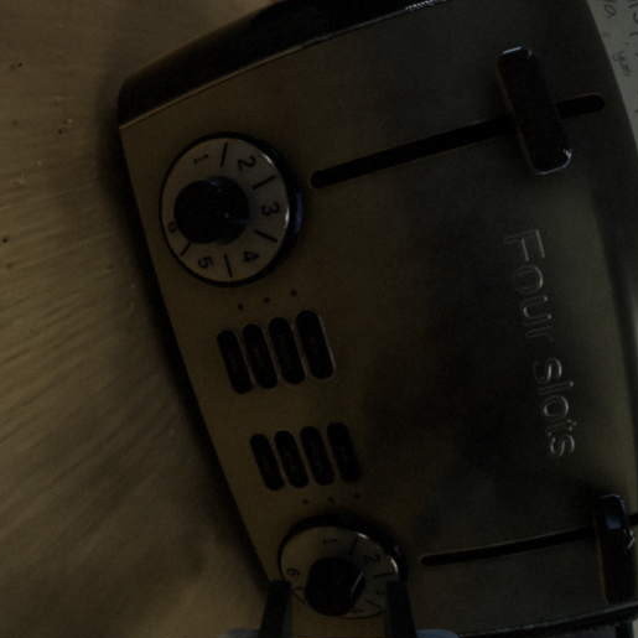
Operator: What move in the plane perpendicular to the gripper's axis makes the tool tip face point (188, 252) head-on (millimetres)?
Robot: 50 mm left, 121 mm up
Operator: point (354, 498) relative to the jaws, all three axes please
I need it in millimetres.
Robot: 6 mm right, 35 mm up, 18 mm forward
Operator: Using the camera on the wrist, should the hand be nudged up or down to point right at point (119, 110)?
Robot: Up
Operator: Estimate the left/right move needed to align the gripper with point (119, 110). I need it in millimetres.
Robot: 82 mm left
Operator: After going 41 mm forward, am I still short of point (119, 110)? (yes/no)
Robot: No
